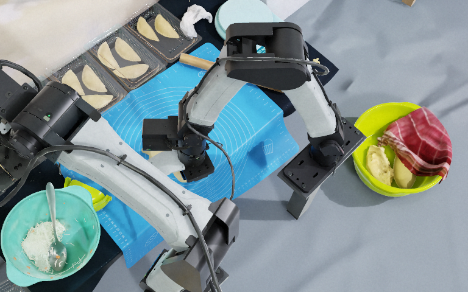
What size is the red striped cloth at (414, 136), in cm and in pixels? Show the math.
Real size: about 19.8 cm
Edges: (395, 121), (450, 164)
Size in pixels = sqrt((450 - 395)^2 + (164 - 121)^2) = 70 px
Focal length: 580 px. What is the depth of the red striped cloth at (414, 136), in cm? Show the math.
Depth = focal length * real size / size in pixels = 580 * 19.8 / 70 = 164.1 cm
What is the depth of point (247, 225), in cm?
152.6
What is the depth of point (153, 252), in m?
1.476
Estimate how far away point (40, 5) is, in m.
1.248
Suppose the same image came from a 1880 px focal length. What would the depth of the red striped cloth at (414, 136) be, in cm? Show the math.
Depth = focal length * real size / size in pixels = 1880 * 19.8 / 70 = 531.8 cm
